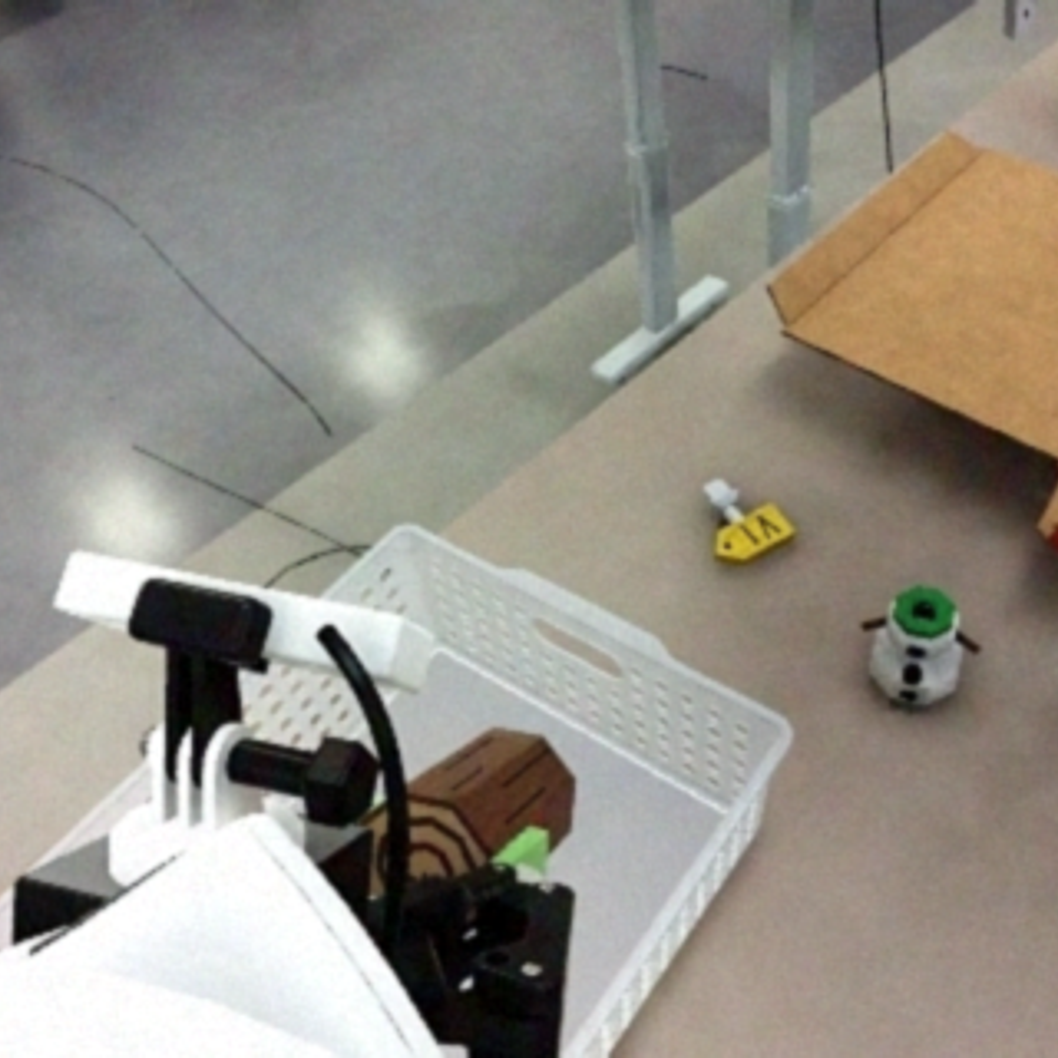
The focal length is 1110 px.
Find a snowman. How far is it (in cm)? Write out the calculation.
Location: (927, 669)
Opposite edges: (876, 679), (958, 618)
Apparent size = √((958 - 876)² + (679 - 618)²) = 102 px
Physical size ≈ 4.8 cm
Distance from the camera = focal length · physical size / apparent size = 1110 · 4.8 / 102 = 52.2 cm
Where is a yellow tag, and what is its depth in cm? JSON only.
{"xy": [762, 524], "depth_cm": 58.2}
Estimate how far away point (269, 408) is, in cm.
218.2
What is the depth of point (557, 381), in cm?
213.7
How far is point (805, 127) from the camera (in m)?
1.641
